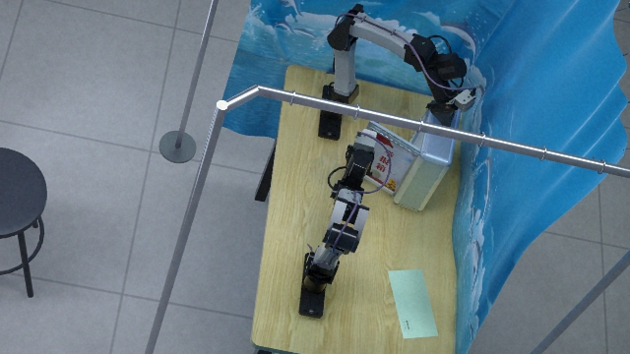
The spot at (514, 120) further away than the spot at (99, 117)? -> no
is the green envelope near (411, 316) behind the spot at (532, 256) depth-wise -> no
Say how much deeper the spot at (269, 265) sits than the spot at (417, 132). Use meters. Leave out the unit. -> 1.11
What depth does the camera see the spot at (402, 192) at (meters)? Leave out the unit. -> 3.60
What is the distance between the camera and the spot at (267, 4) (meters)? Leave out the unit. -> 3.63
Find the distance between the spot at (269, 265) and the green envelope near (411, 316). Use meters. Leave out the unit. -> 0.44
